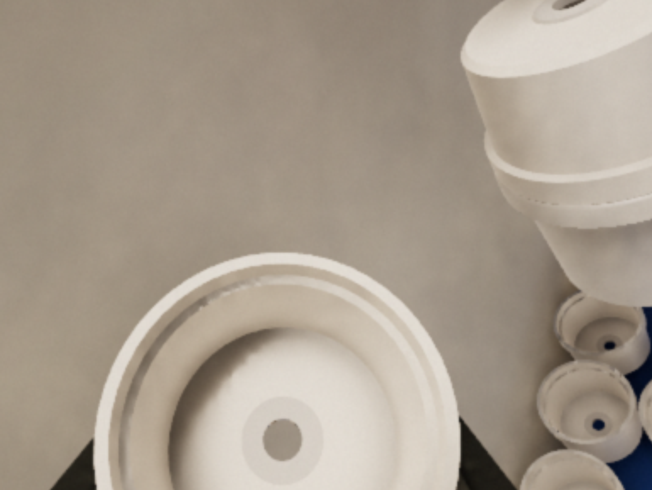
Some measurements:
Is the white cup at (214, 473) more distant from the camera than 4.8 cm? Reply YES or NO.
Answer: YES.
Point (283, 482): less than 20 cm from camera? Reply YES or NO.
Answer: YES.
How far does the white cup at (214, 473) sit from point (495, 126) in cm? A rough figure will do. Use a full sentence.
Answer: Point (495, 126) and the white cup at (214, 473) are 8 cm apart.
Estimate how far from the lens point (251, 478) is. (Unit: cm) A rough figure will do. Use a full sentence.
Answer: Point (251, 478) sits 10 cm from the camera.
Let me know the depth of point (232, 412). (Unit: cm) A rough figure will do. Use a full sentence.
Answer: From the lens, point (232, 412) is about 11 cm away.
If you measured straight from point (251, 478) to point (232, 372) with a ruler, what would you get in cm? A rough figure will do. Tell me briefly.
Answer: Straight-line distance, point (251, 478) to point (232, 372): 2 cm.
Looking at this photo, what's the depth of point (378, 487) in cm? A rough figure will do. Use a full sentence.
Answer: In this image, the depth of point (378, 487) is roughly 10 cm.
